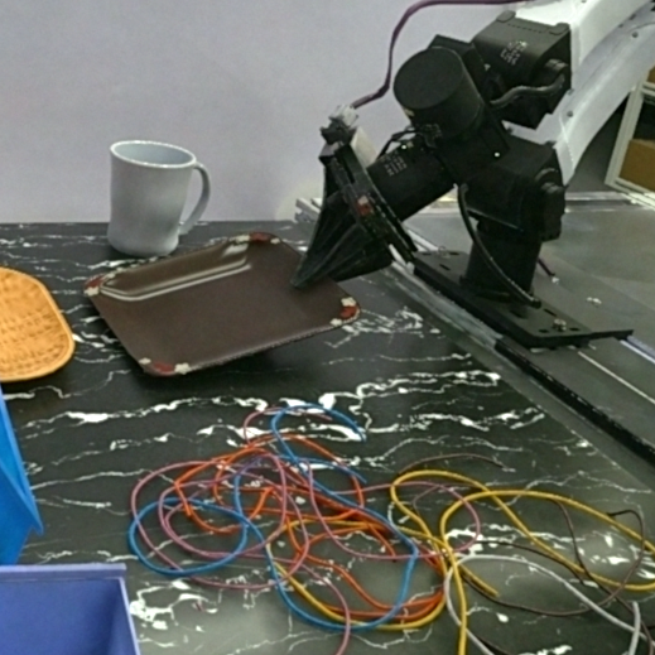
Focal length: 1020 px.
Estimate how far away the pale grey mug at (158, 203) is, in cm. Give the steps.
Physical span ≈ 11.8 cm
Edge pixels: (157, 257), (161, 142)
Span in pixels = √((161 − 157)² + (257 − 142)²) = 115 px
Depth = focal length × physical span / span in pixels = 1020 × 11.8 / 115 = 104.7 cm
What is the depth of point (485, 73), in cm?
80.5
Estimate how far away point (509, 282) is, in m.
0.89
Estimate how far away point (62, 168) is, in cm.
113.2
